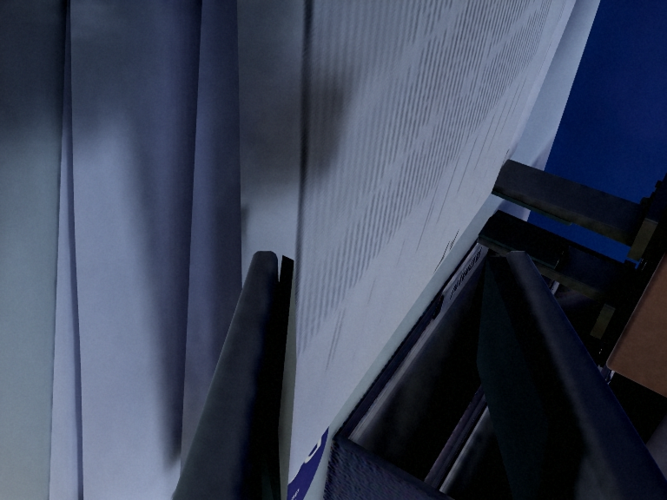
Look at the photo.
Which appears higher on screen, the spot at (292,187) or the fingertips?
the spot at (292,187)
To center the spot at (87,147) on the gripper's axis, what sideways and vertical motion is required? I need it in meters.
0.061 left, 0.014 up
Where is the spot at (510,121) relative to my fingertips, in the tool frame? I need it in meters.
0.064 right, 0.032 down, 0.203 forward
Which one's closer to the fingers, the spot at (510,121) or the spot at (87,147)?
spot at (87,147)
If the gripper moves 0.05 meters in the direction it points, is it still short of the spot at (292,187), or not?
no
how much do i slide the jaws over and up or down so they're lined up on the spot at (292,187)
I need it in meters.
0.017 left, 0.013 up
